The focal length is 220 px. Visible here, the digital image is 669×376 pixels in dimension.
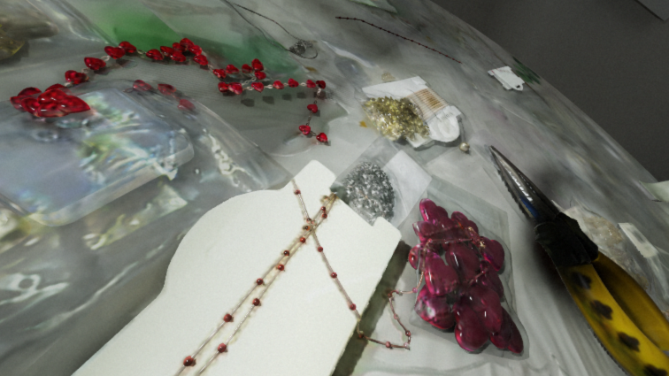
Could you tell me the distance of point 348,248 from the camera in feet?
0.279

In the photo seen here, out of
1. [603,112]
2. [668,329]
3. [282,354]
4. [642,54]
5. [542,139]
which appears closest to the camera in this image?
[282,354]

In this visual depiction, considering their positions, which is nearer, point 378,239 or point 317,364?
point 317,364

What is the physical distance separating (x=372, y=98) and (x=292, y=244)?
0.117 m

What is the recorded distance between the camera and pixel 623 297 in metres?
0.138

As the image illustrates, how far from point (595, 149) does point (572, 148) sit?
0.304 ft

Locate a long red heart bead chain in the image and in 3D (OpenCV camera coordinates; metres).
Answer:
(57, 100), at (-0.083, -0.026, 0.064)

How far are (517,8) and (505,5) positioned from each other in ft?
0.172

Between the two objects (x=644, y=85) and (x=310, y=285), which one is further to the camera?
(x=644, y=85)

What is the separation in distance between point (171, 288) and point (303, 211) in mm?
46

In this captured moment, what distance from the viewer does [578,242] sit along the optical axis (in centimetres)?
14.0

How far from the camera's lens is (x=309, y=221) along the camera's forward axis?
8.2 cm

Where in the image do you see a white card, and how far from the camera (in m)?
(288, 269), 0.074 m

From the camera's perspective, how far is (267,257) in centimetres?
7.3

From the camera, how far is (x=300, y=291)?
0.237ft

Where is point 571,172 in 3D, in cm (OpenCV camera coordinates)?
(26.4, -1.6, 24.9)

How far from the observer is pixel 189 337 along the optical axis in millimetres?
58

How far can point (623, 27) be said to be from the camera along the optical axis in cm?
97.8

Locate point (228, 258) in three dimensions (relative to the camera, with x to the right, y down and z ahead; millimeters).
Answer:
(-34, 23, 69)
